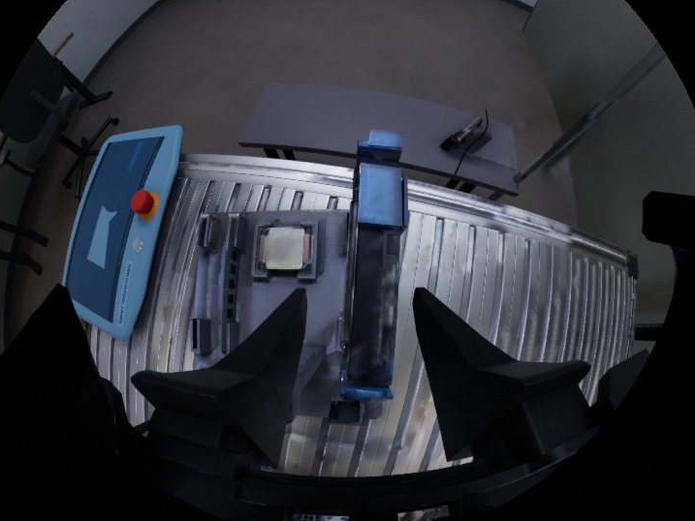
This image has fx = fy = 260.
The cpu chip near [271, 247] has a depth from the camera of 25.1 centimetres.
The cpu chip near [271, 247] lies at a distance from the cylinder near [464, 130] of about 62.0 centimetres.
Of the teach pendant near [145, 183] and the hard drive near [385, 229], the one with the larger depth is the teach pendant.
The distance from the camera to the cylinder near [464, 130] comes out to 59.3 centimetres.
